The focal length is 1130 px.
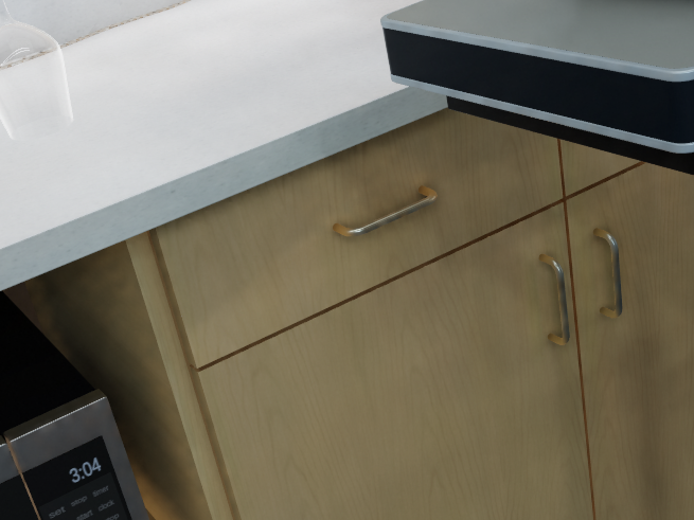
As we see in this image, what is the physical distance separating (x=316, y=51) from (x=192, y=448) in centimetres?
43.3

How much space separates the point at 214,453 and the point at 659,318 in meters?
0.583

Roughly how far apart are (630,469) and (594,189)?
1.302 feet

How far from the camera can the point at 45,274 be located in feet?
4.482

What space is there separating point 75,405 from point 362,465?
318 mm

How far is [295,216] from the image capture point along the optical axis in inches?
41.56

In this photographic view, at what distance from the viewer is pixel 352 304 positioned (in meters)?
1.120

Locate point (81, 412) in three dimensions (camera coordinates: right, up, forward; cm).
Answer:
(-24.7, -14.1, 103.7)

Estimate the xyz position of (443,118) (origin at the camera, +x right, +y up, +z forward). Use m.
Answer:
(0.093, 0.136, 1.115)

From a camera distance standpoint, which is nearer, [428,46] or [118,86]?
[428,46]

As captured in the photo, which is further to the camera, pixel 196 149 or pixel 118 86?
pixel 118 86

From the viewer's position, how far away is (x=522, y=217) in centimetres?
121.5

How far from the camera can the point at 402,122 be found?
105.5 cm

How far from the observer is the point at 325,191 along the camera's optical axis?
1.066m

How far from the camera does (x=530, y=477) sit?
1.335 metres

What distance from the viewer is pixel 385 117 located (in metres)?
1.043

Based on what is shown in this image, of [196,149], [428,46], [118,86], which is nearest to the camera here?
[428,46]
